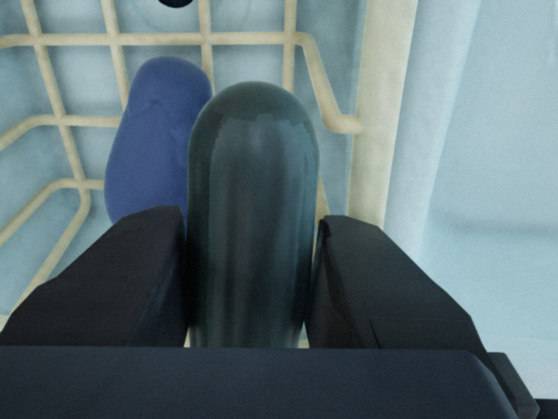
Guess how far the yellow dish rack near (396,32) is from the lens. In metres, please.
0.074m

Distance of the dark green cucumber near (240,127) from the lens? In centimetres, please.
6.8cm

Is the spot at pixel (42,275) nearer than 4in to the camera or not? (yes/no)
no

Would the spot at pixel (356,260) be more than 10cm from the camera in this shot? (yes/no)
no

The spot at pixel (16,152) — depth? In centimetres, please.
15.1cm

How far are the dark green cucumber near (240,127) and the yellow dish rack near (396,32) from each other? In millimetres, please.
29mm

